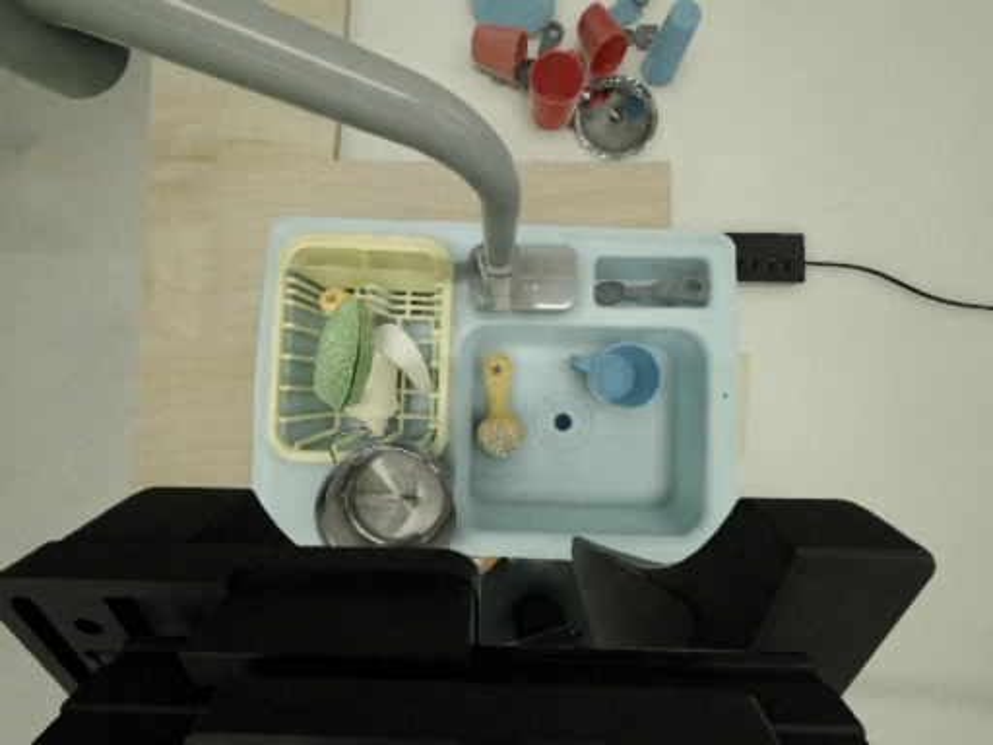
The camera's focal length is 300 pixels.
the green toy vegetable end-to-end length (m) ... 0.098
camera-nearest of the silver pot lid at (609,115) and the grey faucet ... grey faucet
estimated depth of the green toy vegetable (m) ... 0.233
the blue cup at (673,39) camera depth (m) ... 0.311
